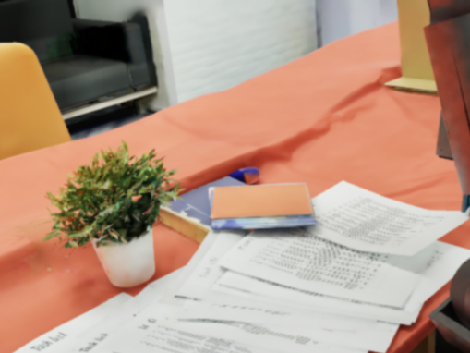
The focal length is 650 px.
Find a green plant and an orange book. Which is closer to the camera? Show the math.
Green plant: at (128, 239), depth ~ 107.1 cm
Orange book: at (270, 205), depth ~ 125.1 cm
Compare the depths: 107.1 < 125.1
Closer: green plant
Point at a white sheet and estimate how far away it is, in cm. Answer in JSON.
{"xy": [356, 228], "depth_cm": 121.2}
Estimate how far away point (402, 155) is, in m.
1.549
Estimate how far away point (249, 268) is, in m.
1.100
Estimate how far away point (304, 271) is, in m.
1.092
